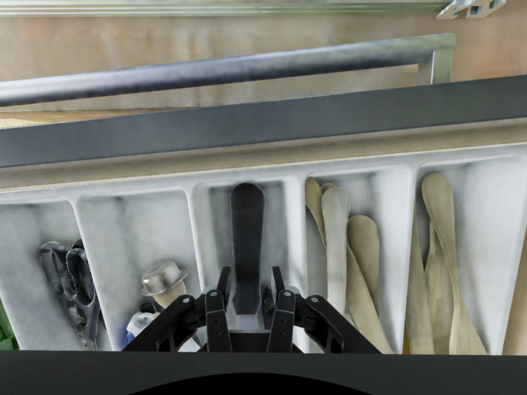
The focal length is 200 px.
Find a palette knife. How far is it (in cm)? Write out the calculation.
Position in the image: (247, 213)
Opposite edges: (233, 256), (261, 256)
Size in pixels = 261 - 233 = 28 px
Actual size ≈ 2.8 cm
Distance from the camera = focal length · actual size / size in pixels = 200 · 2.8 / 28 = 20.0 cm
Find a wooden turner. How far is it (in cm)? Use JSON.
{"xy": [464, 329], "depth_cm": 19.8}
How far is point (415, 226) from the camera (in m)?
0.201
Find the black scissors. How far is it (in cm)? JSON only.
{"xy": [68, 295], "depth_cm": 21.8}
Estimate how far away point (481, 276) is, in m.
0.202
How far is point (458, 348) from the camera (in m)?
0.197
